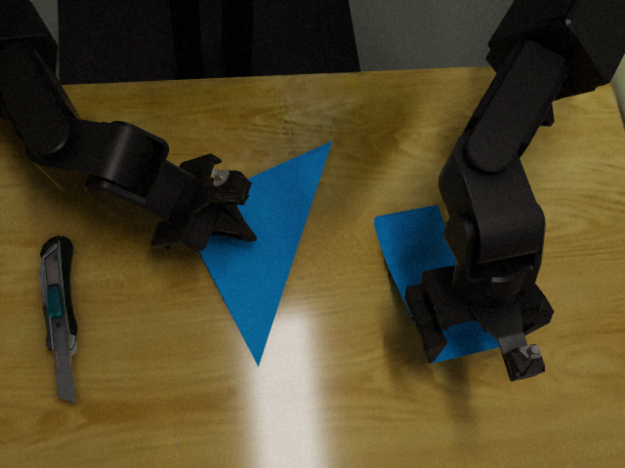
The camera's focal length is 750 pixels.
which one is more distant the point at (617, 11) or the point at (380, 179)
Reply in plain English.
The point at (380, 179), by depth.
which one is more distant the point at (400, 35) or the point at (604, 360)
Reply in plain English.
The point at (400, 35), by depth.
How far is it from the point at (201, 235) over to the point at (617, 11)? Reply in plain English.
Roughly 45.6cm.
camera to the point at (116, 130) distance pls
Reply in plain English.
I'd estimate 71.9cm.
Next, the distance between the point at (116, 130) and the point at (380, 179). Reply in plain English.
~33.9cm
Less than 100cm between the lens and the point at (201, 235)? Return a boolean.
true
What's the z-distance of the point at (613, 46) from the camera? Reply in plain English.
69.8cm or so.
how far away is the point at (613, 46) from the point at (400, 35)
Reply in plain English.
Estimated: 122.6cm.
